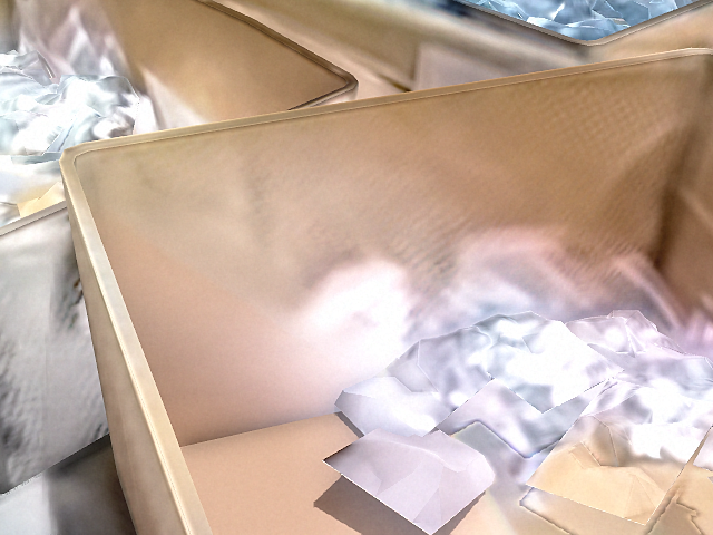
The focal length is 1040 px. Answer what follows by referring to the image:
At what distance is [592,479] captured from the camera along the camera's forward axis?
13.61 inches

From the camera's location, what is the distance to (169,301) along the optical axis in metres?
0.346

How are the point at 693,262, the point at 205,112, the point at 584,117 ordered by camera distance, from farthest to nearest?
the point at 205,112 > the point at 693,262 > the point at 584,117

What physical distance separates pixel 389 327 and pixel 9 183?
24.6 centimetres

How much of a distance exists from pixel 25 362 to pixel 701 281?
0.828ft

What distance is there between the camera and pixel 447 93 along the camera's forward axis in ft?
1.130

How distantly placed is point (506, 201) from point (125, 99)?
0.785 ft

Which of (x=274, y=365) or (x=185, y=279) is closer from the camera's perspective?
(x=185, y=279)

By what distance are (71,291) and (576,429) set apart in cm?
18.2

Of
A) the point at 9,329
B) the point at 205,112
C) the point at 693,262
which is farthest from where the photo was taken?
the point at 205,112

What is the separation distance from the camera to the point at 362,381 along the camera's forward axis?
0.397 metres

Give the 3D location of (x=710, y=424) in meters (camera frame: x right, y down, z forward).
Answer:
(0.124, 0.055, 0.364)

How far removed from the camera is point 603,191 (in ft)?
1.290

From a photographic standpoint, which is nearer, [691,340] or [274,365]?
[274,365]

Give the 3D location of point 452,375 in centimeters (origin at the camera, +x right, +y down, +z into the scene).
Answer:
(3.6, 4.0, 38.8)

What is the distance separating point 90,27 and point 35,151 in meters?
0.089

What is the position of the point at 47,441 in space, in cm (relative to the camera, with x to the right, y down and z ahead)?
(-11.0, 6.2, 36.8)

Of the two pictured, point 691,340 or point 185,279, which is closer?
point 185,279

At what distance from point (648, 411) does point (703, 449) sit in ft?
0.072

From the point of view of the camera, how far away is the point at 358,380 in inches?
15.61

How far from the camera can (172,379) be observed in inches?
14.32

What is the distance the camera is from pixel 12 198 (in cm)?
51.8

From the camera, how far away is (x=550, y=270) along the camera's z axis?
1.327 feet
